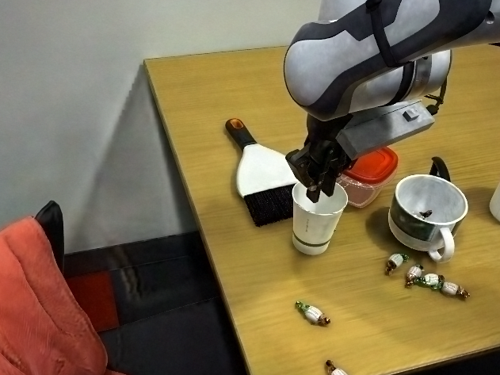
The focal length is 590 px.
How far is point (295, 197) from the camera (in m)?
0.96
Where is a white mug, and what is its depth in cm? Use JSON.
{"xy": [411, 189], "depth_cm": 103.3}
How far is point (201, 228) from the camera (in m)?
1.01
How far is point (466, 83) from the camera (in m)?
1.42
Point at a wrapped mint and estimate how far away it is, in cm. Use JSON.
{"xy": [318, 315], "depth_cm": 87.3}
